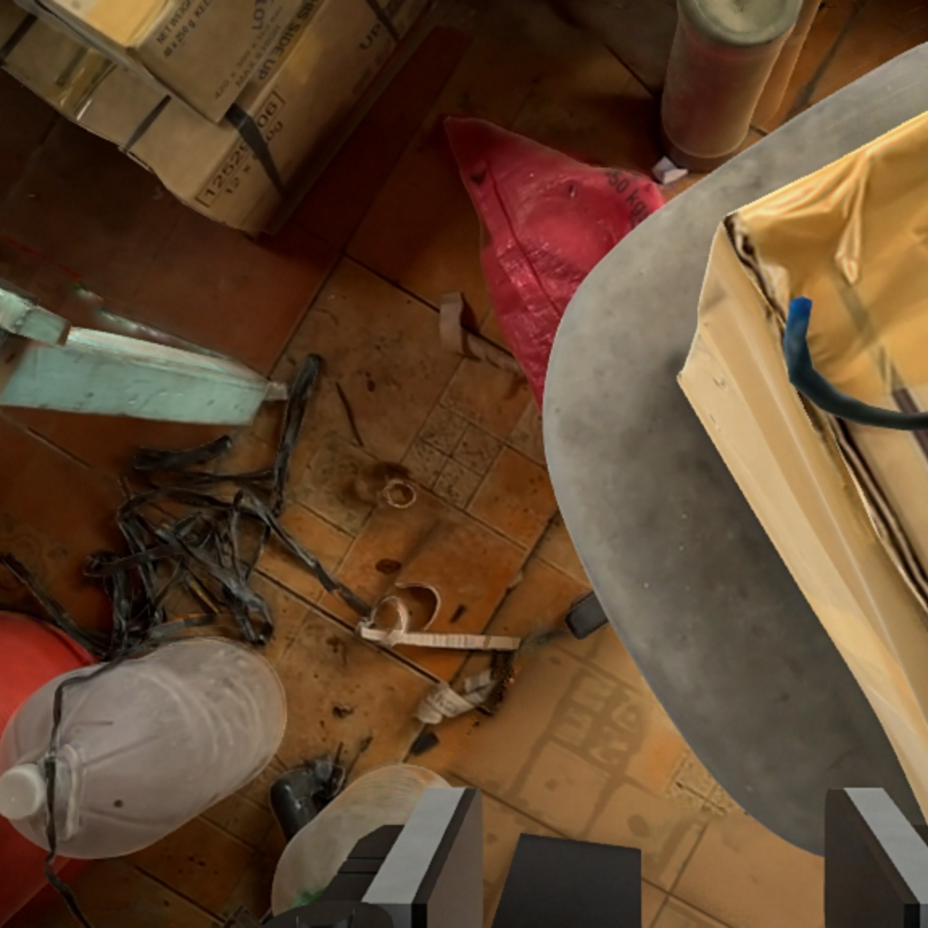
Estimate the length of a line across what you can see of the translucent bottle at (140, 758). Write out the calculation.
True span ≈ 18.0 cm
Edge pixels: (62, 673), (194, 816)
Span in the image = √((194 - 62)² + (816 - 673)²) = 195 px
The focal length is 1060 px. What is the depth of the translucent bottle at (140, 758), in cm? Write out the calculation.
Depth = focal length × true span / span in the image = 1060 × 18.0 / 195 = 97.8 cm
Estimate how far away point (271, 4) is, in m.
0.978
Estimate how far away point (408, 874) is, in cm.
11.1
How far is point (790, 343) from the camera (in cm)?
22.5
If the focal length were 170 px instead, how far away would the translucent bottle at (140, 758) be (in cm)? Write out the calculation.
Depth = focal length × true span / span in the image = 170 × 18.0 / 195 = 15.7 cm
